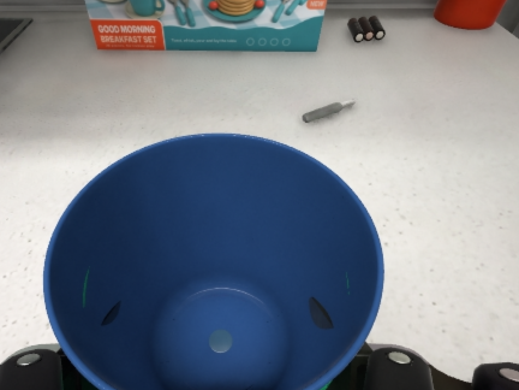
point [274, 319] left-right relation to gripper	Right.
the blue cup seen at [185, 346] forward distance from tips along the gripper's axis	0.3 inches.
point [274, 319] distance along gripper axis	0.6 inches.
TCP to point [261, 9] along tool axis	12.0 inches.
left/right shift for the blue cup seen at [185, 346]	Left 0.5 inches.
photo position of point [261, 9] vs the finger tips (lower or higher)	Higher.
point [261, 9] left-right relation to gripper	Right.
